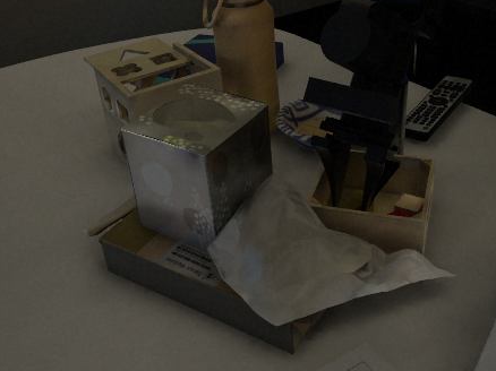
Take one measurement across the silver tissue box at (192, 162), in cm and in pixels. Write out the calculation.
True span ≈ 16.8 cm
Edge pixels: (171, 237), (214, 89)
Span in pixels = √((214 − 171)² + (237 − 89)²) = 154 px
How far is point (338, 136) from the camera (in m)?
0.660
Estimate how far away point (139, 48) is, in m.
0.975
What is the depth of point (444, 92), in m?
1.001
